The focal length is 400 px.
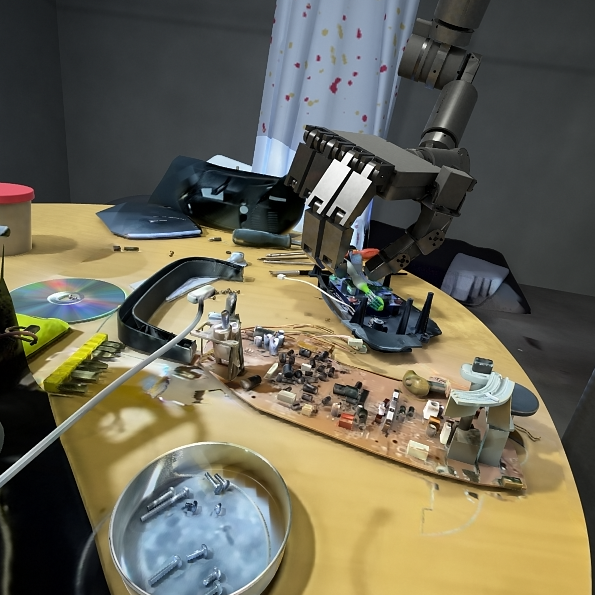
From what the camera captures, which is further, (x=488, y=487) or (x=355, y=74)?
(x=355, y=74)

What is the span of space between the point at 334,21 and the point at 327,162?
1695 mm

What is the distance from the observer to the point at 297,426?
30.5 cm

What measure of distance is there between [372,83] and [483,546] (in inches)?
79.71

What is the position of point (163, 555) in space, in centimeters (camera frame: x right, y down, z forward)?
(-6.7, 12.9, 20.3)

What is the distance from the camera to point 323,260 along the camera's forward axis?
18.36 inches

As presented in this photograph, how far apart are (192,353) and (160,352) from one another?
0.730ft

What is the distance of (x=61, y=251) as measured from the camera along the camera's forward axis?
57.9 centimetres

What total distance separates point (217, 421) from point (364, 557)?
0.441ft

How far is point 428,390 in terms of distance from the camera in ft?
1.147

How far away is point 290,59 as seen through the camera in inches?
69.91

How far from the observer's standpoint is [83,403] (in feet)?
0.978

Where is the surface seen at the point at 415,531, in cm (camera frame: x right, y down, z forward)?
(6.9, 13.7, 23.7)

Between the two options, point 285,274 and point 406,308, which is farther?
point 285,274

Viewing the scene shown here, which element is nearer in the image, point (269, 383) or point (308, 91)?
point (269, 383)

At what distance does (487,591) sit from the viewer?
210mm

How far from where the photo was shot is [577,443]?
1.590ft
